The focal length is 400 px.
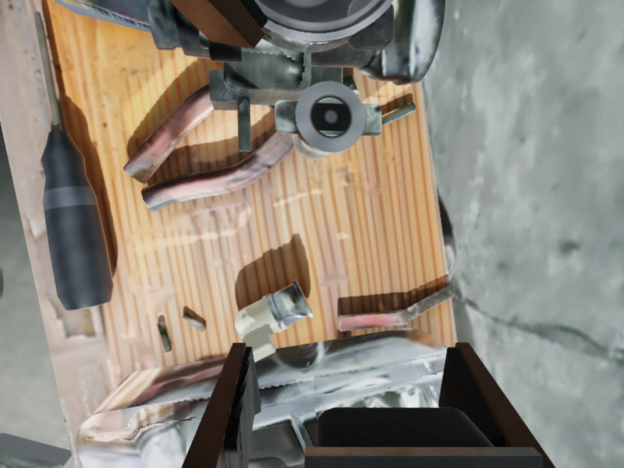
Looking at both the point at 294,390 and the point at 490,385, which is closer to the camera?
the point at 490,385

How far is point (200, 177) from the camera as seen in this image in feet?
0.73

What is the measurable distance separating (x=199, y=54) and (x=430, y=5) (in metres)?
0.08

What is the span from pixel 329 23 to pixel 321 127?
0.03 m

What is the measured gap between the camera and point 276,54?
0.12 m

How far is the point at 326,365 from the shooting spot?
0.21 metres

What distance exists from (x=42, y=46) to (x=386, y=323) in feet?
0.81

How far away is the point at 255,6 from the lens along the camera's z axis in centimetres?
8.9

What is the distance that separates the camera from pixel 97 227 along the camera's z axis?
0.21 metres

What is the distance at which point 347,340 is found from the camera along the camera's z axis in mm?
246

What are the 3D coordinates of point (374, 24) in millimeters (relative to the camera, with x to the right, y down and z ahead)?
(16, -53, 102)

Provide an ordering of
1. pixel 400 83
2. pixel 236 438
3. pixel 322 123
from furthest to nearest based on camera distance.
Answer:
pixel 400 83, pixel 322 123, pixel 236 438

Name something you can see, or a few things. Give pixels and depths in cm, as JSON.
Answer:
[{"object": "red handled pliers", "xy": [192, 190], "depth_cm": 22.2}, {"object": "black handled screwdriver", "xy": [76, 206], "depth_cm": 20.6}]

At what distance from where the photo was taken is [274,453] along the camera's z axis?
0.723ft

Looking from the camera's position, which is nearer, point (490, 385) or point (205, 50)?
point (490, 385)

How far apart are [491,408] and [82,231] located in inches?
7.86

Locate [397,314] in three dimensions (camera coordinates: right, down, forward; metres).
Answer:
(0.053, 0.050, 0.248)

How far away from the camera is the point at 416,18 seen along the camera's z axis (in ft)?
0.43
